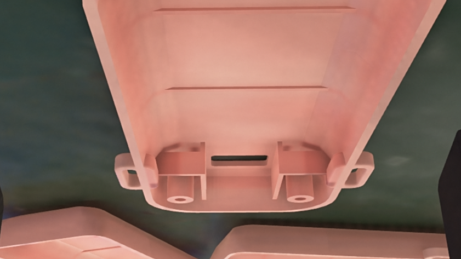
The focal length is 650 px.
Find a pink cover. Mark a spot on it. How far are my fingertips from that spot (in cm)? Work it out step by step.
Where the fingertips would meet: pixel (220, 164), depth ≈ 10.5 cm
Pink cover: pixel (189, 45), depth ≈ 10.3 cm
Forward = object depth − fingertip depth = 10.3 − 10.5 = -0.2 cm
Right of the fingertips ≈ -0.5 cm
Down from the fingertips ≈ -1.9 cm
Distance = √(forward² + right² + down²) = √((-0.2)² + (-0.5)² + (-1.9)²) = 2.0 cm
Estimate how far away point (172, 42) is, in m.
0.102
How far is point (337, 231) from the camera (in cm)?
20.3
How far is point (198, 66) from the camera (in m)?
0.109
